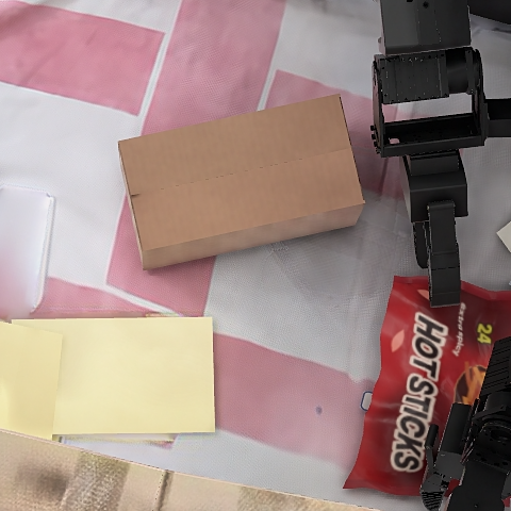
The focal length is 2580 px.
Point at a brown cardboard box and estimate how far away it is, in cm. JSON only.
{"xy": [259, 196], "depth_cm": 238.8}
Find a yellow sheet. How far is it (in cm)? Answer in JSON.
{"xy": [178, 388], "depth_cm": 249.7}
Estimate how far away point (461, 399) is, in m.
2.454
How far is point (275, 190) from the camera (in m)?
2.389
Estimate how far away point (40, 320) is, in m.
2.506
